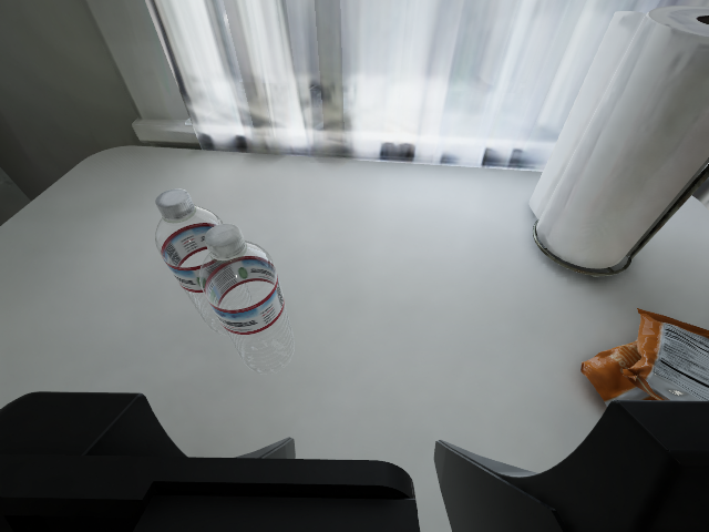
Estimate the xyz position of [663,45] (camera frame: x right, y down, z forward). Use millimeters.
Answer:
(283, -202, 308)

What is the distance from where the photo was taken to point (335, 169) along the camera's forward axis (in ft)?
2.215

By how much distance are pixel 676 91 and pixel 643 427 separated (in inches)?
16.44

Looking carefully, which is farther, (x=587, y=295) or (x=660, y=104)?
(x=587, y=295)

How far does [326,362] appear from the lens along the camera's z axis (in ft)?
1.308

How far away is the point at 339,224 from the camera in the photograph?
1.848 feet

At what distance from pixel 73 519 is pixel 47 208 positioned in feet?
2.527

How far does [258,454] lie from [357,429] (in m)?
0.268

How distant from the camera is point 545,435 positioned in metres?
0.344

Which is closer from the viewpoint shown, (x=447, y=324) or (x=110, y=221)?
(x=447, y=324)

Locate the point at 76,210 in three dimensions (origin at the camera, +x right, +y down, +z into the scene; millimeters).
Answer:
(-493, -99, 595)

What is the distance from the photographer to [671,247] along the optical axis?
52.1cm

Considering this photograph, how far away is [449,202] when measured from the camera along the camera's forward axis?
0.601 meters

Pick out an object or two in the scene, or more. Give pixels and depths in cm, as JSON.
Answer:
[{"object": "white paper towel roll", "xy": [663, 128], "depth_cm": 33.4}, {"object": "wire paper towel holder", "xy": [660, 224], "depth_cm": 43.7}, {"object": "water bottle", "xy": [267, 337], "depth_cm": 32.7}]

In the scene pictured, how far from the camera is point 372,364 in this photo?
39.7 centimetres

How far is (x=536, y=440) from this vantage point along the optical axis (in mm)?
341

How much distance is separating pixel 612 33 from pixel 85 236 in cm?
78.7
